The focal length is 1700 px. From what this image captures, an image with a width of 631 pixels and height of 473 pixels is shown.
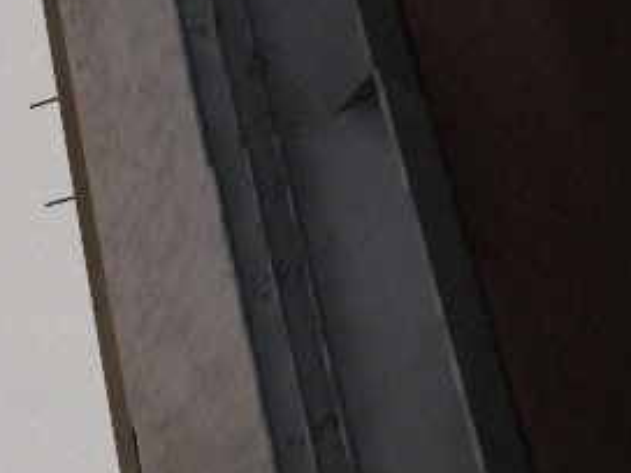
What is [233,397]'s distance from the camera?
60.2cm

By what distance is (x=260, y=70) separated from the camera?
606 mm

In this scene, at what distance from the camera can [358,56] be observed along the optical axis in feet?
1.93

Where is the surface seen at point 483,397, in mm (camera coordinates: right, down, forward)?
(52, 49, 525)

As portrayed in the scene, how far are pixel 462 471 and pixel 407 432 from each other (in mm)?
24

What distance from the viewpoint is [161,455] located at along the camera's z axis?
0.61 m

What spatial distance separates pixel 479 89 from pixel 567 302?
0.09m

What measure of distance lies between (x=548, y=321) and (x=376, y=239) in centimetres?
7.0

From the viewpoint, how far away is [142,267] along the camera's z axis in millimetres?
642

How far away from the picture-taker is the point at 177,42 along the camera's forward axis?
0.66 meters

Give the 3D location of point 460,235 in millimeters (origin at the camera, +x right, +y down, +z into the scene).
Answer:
(48, 0, 564)

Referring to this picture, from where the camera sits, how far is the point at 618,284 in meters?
0.67

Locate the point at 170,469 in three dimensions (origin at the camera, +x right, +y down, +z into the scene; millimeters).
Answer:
(-52, 84, 610)

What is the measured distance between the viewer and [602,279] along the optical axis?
0.65 meters

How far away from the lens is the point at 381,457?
0.54m
